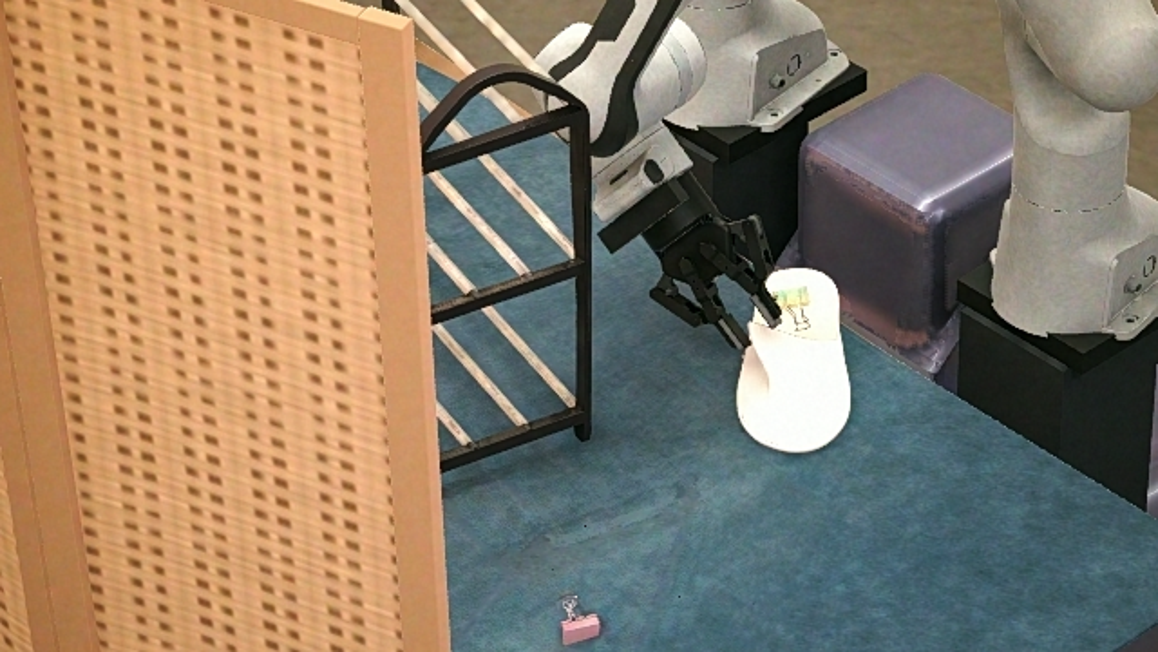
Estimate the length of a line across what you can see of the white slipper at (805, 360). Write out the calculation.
Physical size ≈ 9.8 cm
Edges: (744, 360), (844, 360)
Size in the image = 844 − 744 = 100 px
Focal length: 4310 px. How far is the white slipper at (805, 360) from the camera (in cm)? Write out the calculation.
Distance = focal length × physical size / size in the image = 4310 × 9.8 / 100 = 422.4 cm
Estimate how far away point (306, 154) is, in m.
3.111
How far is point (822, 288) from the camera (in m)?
4.306
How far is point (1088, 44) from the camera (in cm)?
396.5
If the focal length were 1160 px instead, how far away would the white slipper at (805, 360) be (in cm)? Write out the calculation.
Distance = focal length × physical size / size in the image = 1160 × 9.8 / 100 = 113.7 cm
